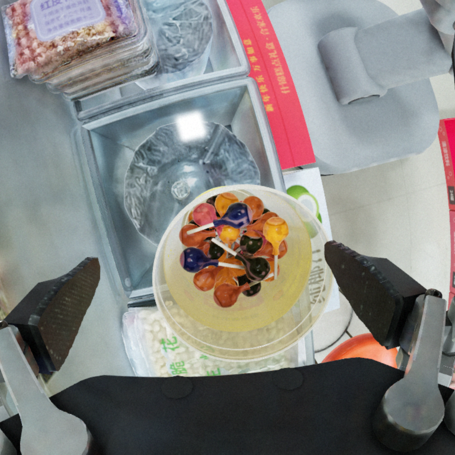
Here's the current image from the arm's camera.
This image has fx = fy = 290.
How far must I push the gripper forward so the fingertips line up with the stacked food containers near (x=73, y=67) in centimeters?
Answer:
18.6 centimeters
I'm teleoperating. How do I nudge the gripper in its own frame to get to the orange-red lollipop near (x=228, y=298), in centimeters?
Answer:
2.6 centimeters right, 9.7 centimeters down and 11.2 centimeters forward
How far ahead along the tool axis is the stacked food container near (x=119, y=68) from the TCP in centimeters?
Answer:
23.2 centimeters
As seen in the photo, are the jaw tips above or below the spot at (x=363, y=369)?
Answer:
above
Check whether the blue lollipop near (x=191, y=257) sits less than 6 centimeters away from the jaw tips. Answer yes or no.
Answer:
no
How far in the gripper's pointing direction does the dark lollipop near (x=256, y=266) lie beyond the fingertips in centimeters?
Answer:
11.9 centimeters
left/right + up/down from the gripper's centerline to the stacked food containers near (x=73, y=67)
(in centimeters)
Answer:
14.7 centimeters left and 14.2 centimeters up
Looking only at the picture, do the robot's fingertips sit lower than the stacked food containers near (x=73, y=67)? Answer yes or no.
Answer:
yes
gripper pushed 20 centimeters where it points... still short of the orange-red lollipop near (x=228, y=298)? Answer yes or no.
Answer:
no
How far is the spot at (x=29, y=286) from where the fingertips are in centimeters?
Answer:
19.5 centimeters
